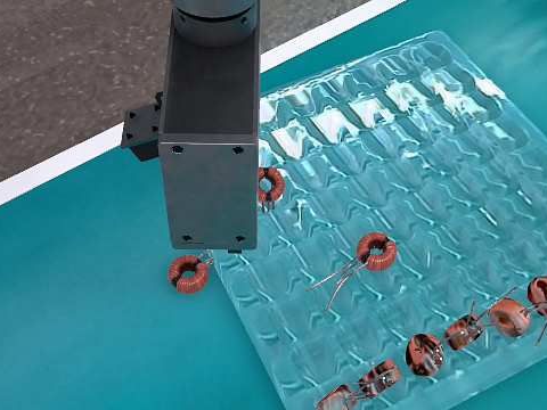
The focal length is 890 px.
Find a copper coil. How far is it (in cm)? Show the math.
Location: (181, 285)
Edges: (168, 278), (207, 269)
Apparent size = √((207 - 168)² + (278 - 269)²) = 40 px
Physical size ≈ 2.7 cm
Distance = focal length × physical size / apparent size = 890 × 2.7 / 40 = 60.1 cm
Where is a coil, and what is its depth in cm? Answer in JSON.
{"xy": [467, 322], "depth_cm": 55.7}
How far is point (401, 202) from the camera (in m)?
0.646
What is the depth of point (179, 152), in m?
0.393
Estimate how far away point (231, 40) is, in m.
0.426
